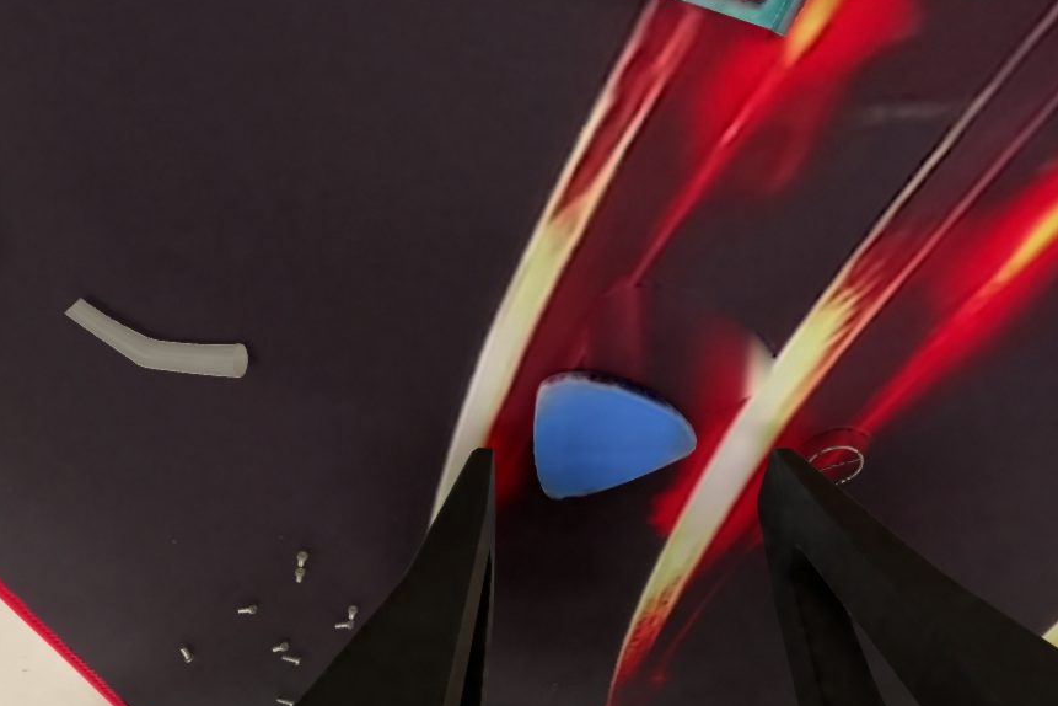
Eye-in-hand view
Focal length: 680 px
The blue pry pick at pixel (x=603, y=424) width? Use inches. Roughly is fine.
Roughly 1 inch.

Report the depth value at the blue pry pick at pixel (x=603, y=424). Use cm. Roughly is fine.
Roughly 12 centimeters from the viewpoint.

